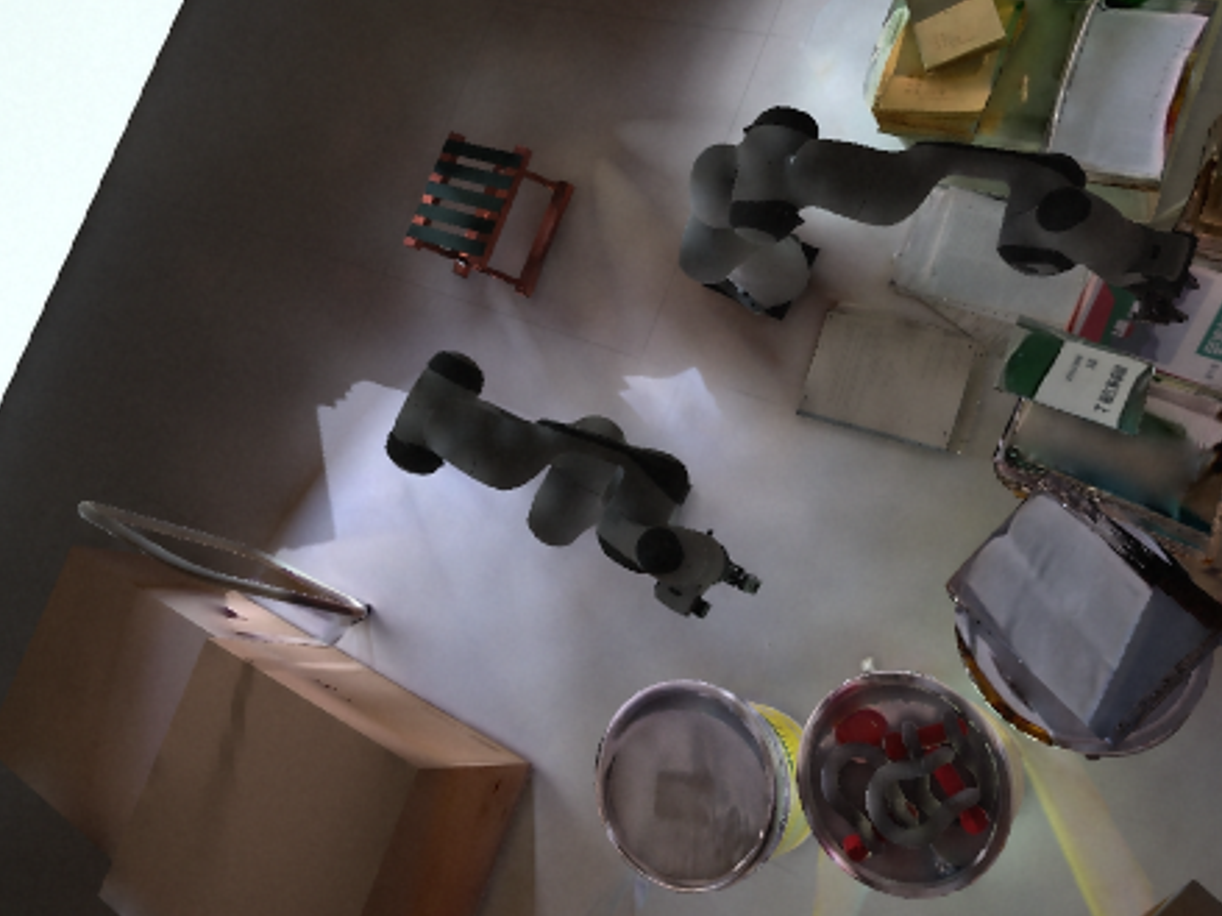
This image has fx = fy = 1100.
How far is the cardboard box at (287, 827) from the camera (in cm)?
221.5
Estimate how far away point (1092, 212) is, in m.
1.490
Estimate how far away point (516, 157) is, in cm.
247.2
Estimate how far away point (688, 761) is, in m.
1.755
